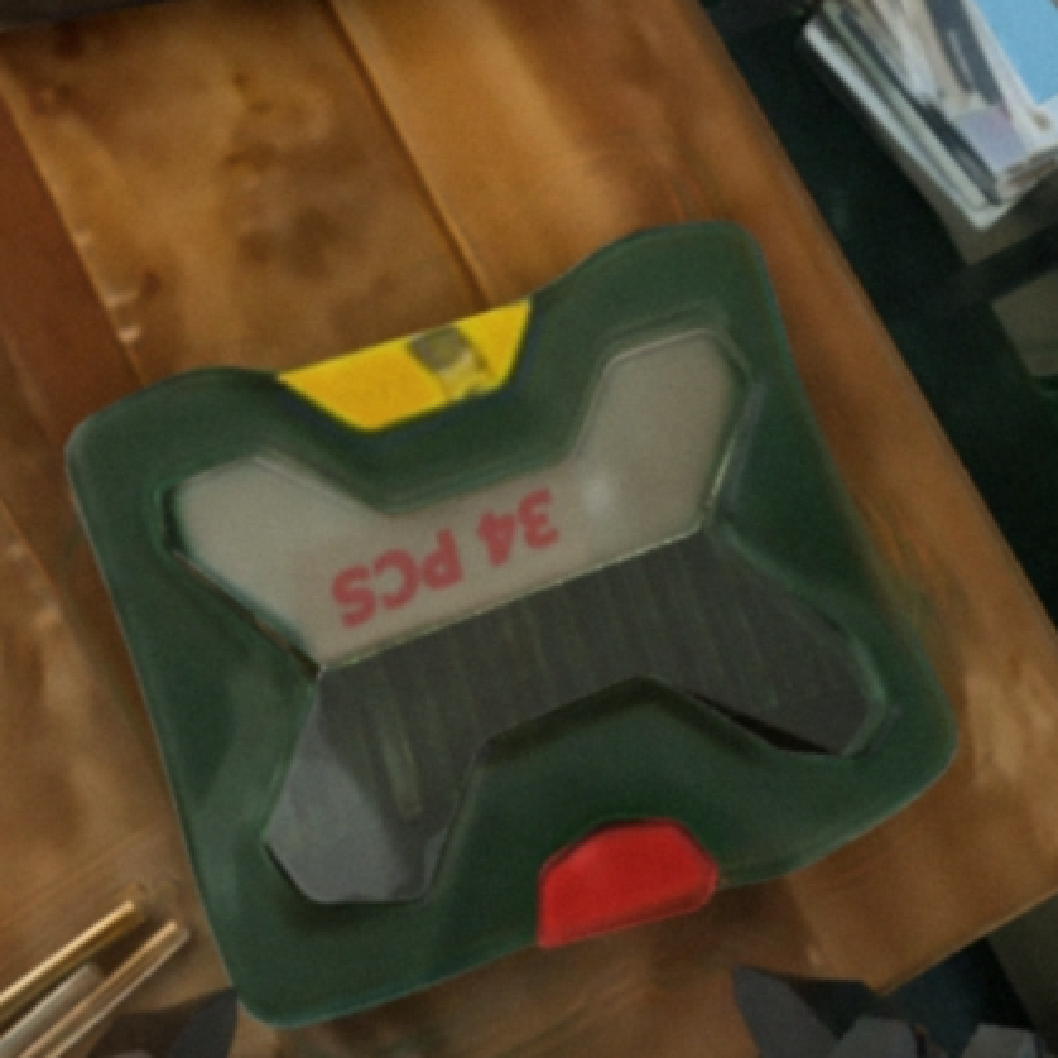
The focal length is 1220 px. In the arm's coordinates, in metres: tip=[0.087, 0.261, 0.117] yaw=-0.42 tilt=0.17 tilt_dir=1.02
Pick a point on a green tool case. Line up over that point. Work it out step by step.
Green tool case: at (382, 784)
Going straight down, the gripper lands at: (476, 957)
Error right in the image ≈ -0.019 m
Error up in the image ≈ 0.038 m
Image right, in the arm's axes = (cos(yaw), sin(yaw)) = (cos(-0.42), sin(-0.42)) = (0.913, -0.408)
Image up, in the arm's axes = (-sin(yaw), cos(yaw)) = (0.408, 0.913)
Move = error right × image right + error up × image up = -0.019 × (0.913, -0.408) + 0.038 × (0.408, 0.913) = (-0.002, 0.042) m
Goal = tip + move = (0.087, 0.261) + (-0.002, 0.042) = (0.085, 0.303) m
Length of the move = √((-0.002)² + 0.042²) = 0.042 m
Already lined up (within 0.02 m)? 0.042 ≥ 0.02, so no
